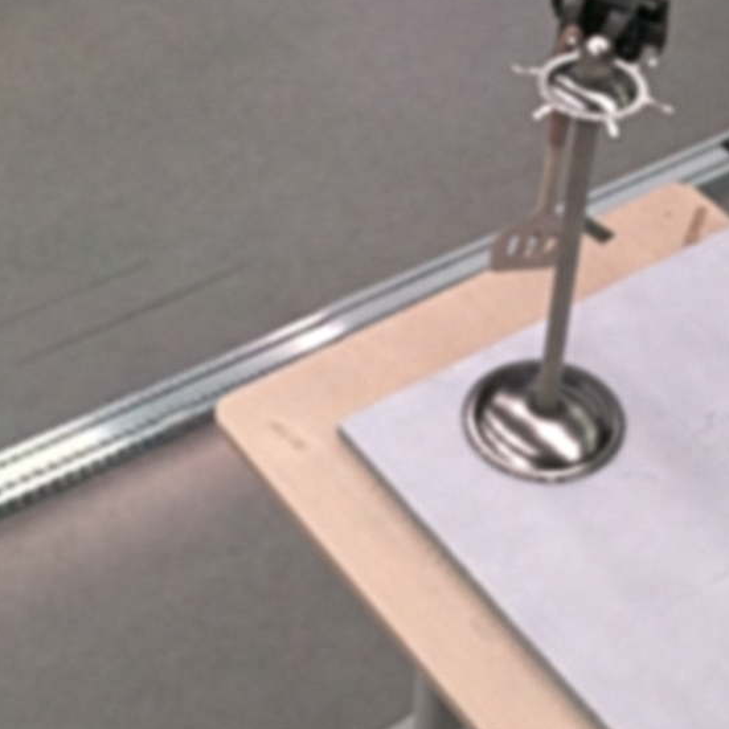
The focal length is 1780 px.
As far as I can tell, the spot at (396, 379) is 6 feet from the camera.
Looking through the camera, the slotted spatula located at (537, 261) is about 5 feet away.
The distance from the spot at (626, 596) to the slotted spatula located at (537, 261) is 1 foot.
Measured from the camera, the utensil stand located at (573, 417) is 5 feet away.
The spot at (527, 300) is farther from the camera than the spot at (626, 596) by 1 foot.
